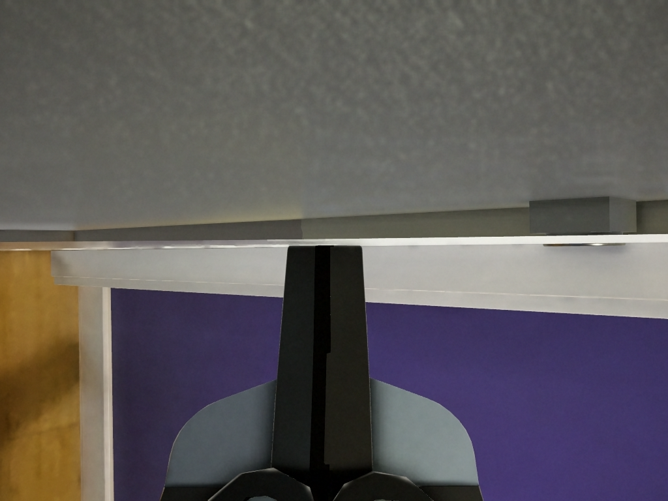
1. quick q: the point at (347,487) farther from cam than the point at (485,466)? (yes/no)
no
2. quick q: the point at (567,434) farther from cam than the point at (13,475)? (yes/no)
no
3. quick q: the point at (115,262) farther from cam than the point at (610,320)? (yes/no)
yes
